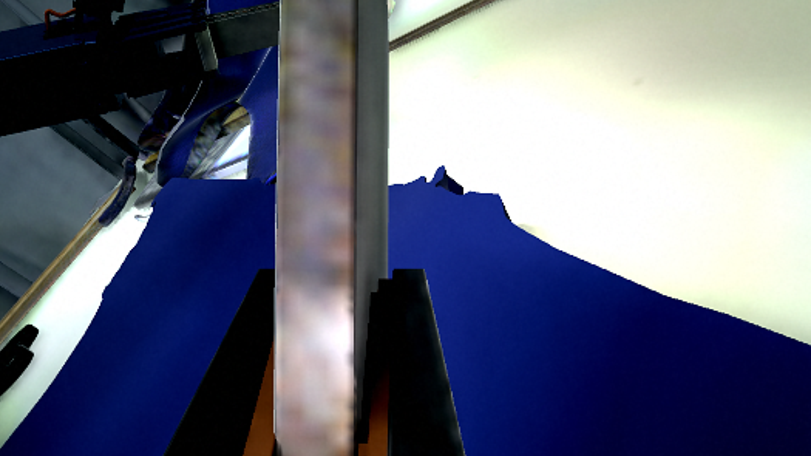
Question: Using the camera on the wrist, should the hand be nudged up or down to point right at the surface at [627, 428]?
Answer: down

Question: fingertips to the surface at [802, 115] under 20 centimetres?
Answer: No

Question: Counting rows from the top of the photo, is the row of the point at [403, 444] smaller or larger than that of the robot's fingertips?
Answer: Larger

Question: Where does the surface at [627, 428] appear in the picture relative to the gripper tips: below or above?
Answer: Below

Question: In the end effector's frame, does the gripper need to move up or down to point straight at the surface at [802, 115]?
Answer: down

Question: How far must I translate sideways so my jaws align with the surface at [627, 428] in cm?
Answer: right by 7.8

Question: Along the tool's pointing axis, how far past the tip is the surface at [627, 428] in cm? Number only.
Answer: 10.3

